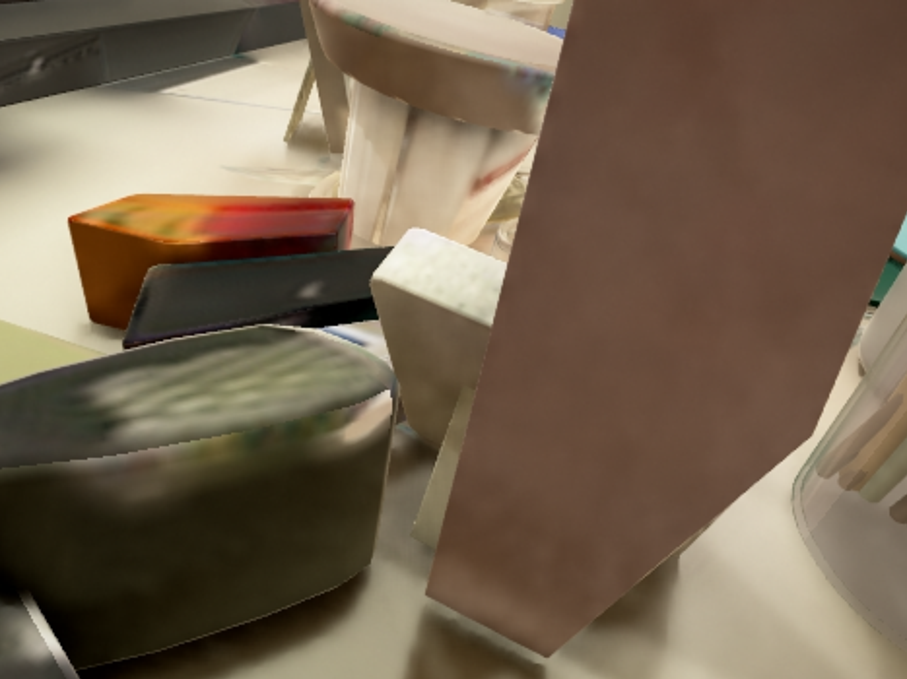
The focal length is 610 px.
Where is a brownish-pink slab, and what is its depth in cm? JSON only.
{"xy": [696, 352], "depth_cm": 4.7}
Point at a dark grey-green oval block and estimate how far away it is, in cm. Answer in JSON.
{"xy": [232, 464], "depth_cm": 7.5}
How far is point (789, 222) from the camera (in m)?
0.038
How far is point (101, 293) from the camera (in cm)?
14.4
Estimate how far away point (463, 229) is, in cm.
21.0
